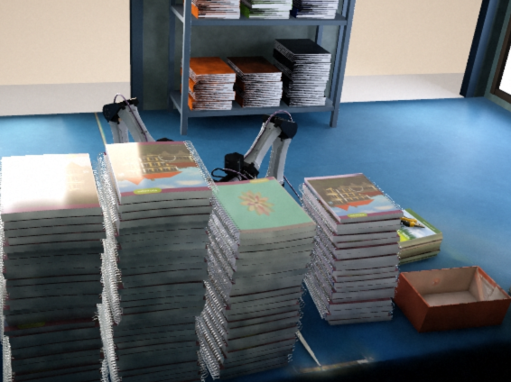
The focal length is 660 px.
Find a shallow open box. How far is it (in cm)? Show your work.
Pixel: (419, 295)
Opposite edges: (396, 304), (508, 293)
Apparent size = sqrt((508 - 396)^2 + (304 - 293)^2) = 113 px
Real size: about 35.6 cm
Distance = focal length * real size / apparent size = 660 * 35.6 / 113 = 207.9 cm
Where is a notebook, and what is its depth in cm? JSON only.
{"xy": [253, 242], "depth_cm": 167.7}
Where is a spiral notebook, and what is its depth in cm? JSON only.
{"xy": [372, 204], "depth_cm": 205.5}
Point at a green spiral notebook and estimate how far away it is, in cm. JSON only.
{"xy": [244, 208], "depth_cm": 177.1}
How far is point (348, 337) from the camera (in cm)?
205.6
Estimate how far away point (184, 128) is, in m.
3.349
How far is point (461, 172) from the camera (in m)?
3.214
